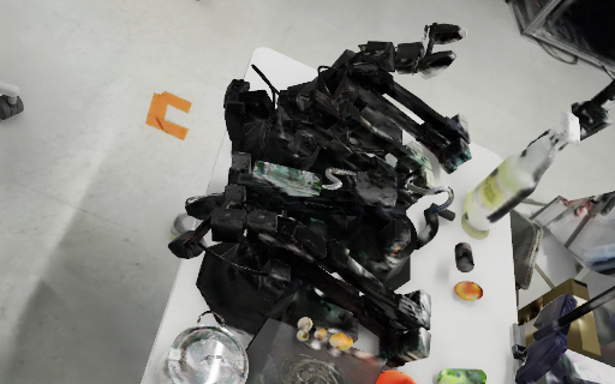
Relative to the camera, the spot at pixel [440, 203] sits at a depth of 1210 mm.
Relative to the camera, the spot at pixel [335, 281] sits at a depth of 899 mm.
Relative to the camera, the bottle at [496, 204] sits at a depth of 1151 mm.
Relative to the camera, the orange toy at [472, 291] sits at a depth of 1071 mm.
Relative to the camera, the spot at pixel [339, 173] sits at a depth of 963 mm.
Relative to the camera, the spot at pixel [173, 300] sits at a depth of 865 mm.
The distance from the bottle at [496, 204] to the orange toy at [472, 291] is 178 mm.
The spot at pixel [83, 95] sits deeper in the scene than the spot at pixel [415, 202], by 676 mm.
